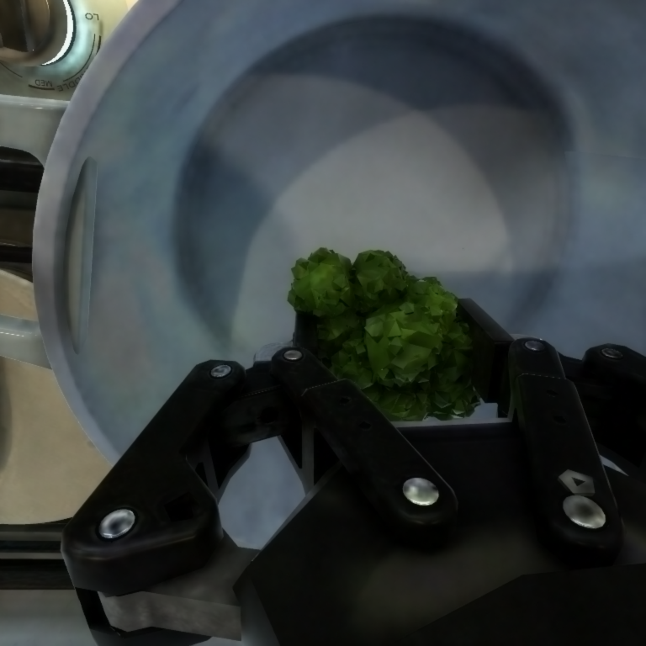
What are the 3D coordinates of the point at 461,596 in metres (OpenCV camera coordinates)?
(0.019, 0.038, 0.063)

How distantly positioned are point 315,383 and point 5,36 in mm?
200

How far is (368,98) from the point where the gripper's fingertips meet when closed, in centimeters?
10.7

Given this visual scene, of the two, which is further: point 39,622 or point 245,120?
point 39,622

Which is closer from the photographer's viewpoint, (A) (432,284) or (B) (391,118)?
(A) (432,284)

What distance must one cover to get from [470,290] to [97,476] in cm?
26.7

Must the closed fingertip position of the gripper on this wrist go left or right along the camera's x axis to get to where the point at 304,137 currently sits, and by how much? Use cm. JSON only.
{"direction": "left", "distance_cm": 3.2}

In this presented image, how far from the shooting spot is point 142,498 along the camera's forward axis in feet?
0.250

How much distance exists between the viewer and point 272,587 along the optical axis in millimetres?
65

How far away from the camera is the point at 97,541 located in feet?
0.226

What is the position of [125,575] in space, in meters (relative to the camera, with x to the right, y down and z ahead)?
(-0.030, 0.039, 0.068)

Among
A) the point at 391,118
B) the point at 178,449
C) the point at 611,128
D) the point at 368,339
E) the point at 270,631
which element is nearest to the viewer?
the point at 270,631

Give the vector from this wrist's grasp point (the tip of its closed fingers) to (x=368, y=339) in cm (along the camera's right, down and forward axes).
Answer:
(-0.8, 0.6, -2.7)

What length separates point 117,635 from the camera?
2.93 inches

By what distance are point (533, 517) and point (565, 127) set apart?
0.196 m

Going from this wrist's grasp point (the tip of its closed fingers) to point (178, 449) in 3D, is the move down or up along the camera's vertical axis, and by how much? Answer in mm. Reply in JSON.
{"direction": "down", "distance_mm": 26}

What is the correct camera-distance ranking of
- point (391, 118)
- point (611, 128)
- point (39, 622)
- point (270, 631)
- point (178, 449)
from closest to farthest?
point (270, 631) < point (178, 449) < point (611, 128) < point (391, 118) < point (39, 622)

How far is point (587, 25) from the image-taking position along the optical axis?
14.6 cm

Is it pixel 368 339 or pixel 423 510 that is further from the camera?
pixel 368 339

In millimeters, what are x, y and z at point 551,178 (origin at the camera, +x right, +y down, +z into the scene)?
(115, -73, 227)

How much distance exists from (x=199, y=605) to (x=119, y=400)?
11.8 centimetres

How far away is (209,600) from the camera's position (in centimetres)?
6.9

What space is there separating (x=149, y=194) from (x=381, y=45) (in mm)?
118

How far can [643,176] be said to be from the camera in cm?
18.0

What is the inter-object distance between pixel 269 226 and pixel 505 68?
0.425 ft

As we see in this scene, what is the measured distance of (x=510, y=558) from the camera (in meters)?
0.068

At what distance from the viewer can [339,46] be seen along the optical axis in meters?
0.194
